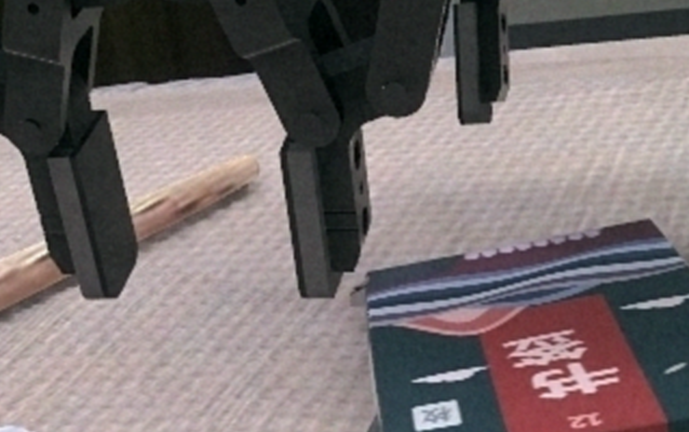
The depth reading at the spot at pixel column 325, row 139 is 37.0 cm.
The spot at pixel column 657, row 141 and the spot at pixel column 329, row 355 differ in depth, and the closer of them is the spot at pixel column 329, row 355.
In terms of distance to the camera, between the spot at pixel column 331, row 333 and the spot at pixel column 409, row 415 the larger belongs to the spot at pixel column 331, row 333.
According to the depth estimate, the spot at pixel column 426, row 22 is 35.3 cm from the camera.
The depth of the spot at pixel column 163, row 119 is 94.9 cm.
